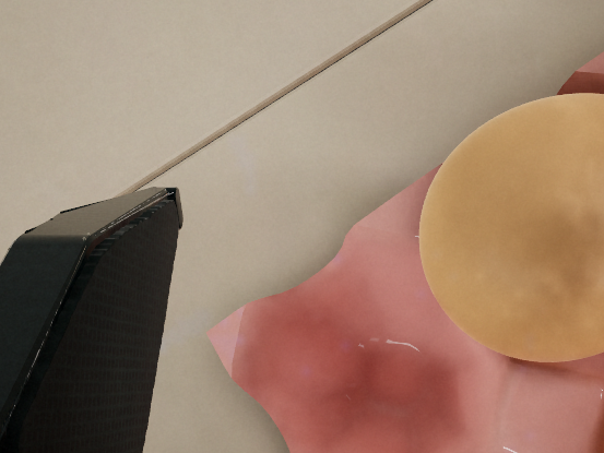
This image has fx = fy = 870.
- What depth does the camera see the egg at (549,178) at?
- 122 mm
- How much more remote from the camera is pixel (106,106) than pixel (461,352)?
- 52 mm
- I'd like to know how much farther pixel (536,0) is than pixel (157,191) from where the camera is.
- 91 mm
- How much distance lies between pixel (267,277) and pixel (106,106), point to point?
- 65 mm
